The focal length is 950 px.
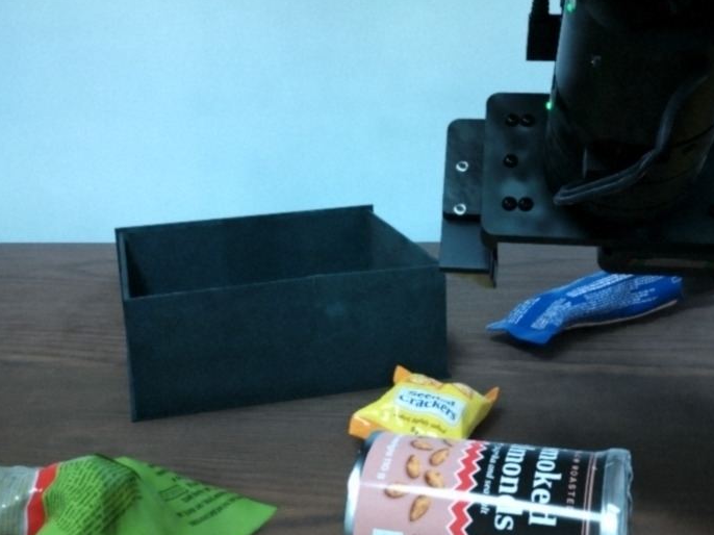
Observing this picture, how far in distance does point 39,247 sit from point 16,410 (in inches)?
17.63

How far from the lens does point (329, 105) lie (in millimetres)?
965

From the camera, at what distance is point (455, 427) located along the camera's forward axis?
0.500 metres

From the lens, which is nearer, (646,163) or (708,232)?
(646,163)

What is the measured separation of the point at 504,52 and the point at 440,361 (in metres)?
0.427

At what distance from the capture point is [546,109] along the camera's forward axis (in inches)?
14.76

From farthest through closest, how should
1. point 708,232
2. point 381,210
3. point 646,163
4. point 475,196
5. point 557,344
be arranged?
point 381,210, point 557,344, point 475,196, point 708,232, point 646,163

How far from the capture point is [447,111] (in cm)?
94.9

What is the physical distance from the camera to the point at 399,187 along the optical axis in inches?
38.46

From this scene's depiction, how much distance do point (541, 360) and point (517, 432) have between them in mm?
113

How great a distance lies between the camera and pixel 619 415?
1.796 ft

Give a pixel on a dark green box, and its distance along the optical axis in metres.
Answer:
(249, 313), 0.568 metres

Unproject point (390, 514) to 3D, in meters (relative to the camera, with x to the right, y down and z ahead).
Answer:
(0.013, 0.092, 0.355)

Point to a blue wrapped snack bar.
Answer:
[533, 317]

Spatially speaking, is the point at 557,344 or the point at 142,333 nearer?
the point at 142,333

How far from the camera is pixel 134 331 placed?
0.552 metres

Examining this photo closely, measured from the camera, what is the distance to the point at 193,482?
45.8cm

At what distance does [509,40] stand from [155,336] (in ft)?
1.713

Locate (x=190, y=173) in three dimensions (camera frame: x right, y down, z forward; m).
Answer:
(-0.176, -0.100, 1.006)
